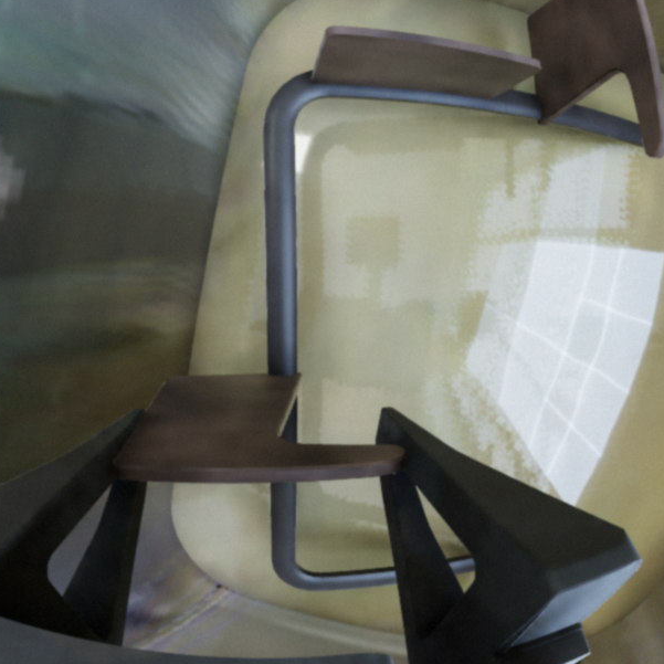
[request] quick check: pixel (104, 236) or pixel (328, 466) closer to cam?
[reply] Pixel (328, 466).
[request] From where this photo was taken, how far away is the dark brown slab @ (195, 434)? No need to be exact.
[reply] Around 0.09 m.
[request] How much distance lies between the dark brown slab @ (195, 434) and pixel (1, 203), point to point? No need to be exact.
[reply] Around 0.07 m.
[request] When you look at this photo, can you tell me which of the two, pixel (1, 203) or pixel (642, 340), is positioned farther away from the camera that took it?
[reply] Pixel (642, 340).
[request] I'm checking: pixel (224, 423) further than 0.05 m from the camera? True or false?
[reply] True.
[request] What's the z-distance of pixel (188, 12) from the camera? No need to be exact.
[reply] Around 0.10 m.
